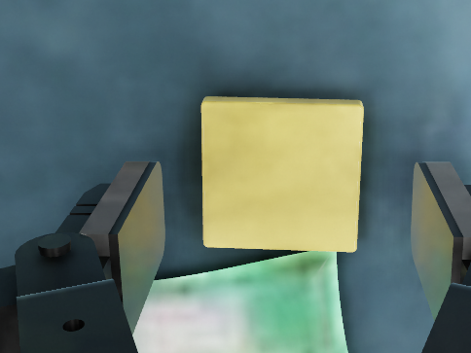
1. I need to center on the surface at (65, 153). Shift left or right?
left
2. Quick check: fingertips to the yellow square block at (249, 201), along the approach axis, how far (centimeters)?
1.1
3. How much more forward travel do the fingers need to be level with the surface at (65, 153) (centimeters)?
1.6
